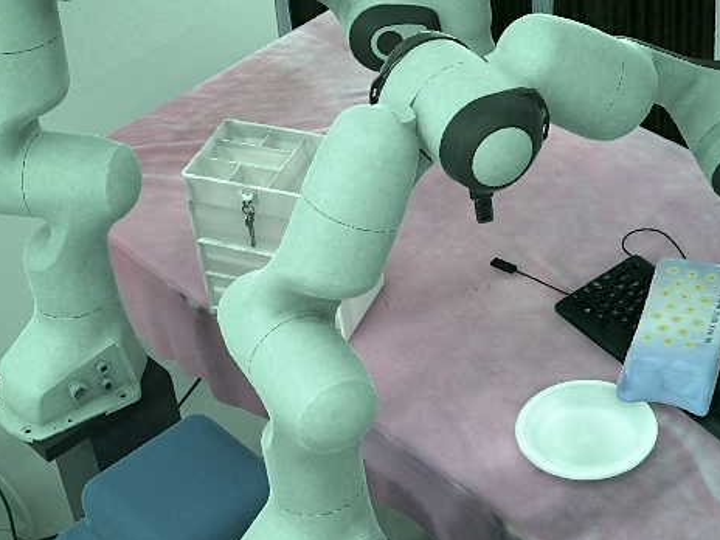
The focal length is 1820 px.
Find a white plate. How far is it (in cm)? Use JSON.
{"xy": [579, 422], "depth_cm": 234.0}
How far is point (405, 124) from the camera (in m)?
1.84
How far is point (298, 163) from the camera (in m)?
2.46
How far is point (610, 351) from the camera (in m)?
2.43
